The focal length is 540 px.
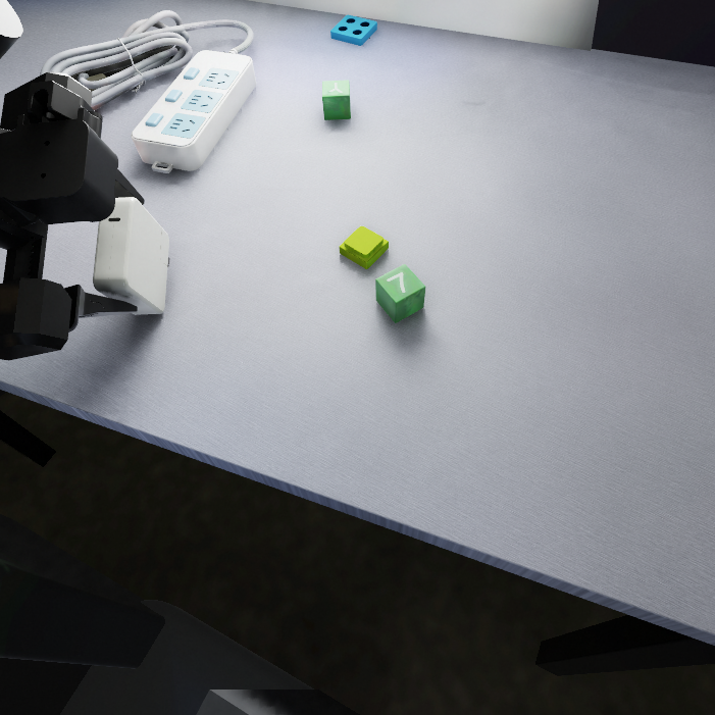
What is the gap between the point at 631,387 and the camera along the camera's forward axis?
40.3 cm

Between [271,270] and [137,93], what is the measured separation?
0.329 meters

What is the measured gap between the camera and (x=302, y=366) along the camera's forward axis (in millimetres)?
423

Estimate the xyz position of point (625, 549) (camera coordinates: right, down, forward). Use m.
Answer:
(0.169, 0.120, 0.347)

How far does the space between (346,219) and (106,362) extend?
0.241 m

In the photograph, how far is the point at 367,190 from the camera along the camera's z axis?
0.521m

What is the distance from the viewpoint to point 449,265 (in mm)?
469

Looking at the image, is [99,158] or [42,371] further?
[42,371]

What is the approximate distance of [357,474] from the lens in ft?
1.240

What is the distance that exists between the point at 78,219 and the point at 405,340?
24.3 centimetres

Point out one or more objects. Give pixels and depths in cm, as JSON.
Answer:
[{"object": "lime green brick", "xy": [367, 253], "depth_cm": 46.1}, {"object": "white power strip", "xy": [165, 137], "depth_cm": 52.6}, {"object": "green cube", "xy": [409, 296], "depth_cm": 41.9}, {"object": "coiled power strip cable", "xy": [118, 70], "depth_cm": 62.0}]

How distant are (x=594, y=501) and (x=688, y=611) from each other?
76 millimetres

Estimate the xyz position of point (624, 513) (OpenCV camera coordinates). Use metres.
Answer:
(0.174, 0.101, 0.358)

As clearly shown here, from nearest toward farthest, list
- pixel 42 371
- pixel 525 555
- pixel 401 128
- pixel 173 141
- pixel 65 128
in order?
1. pixel 65 128
2. pixel 525 555
3. pixel 42 371
4. pixel 173 141
5. pixel 401 128

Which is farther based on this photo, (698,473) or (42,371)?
(42,371)

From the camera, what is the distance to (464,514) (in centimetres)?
36.2

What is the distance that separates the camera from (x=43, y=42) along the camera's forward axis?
68.5 cm

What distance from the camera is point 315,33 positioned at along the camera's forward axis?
2.206 ft
